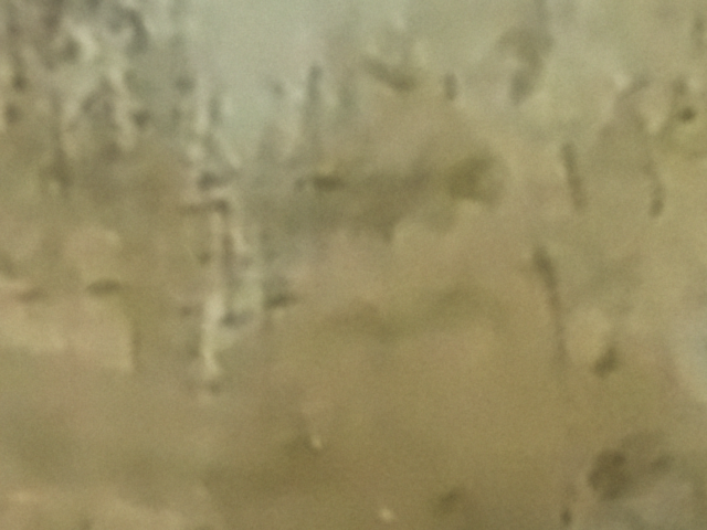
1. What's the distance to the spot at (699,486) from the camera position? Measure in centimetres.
6.1 cm
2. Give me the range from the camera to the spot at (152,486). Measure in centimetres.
6.0 cm
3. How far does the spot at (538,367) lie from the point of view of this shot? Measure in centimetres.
5.9 cm
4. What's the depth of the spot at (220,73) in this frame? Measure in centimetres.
5.4 cm
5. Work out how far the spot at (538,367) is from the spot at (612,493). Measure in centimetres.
1.3 cm
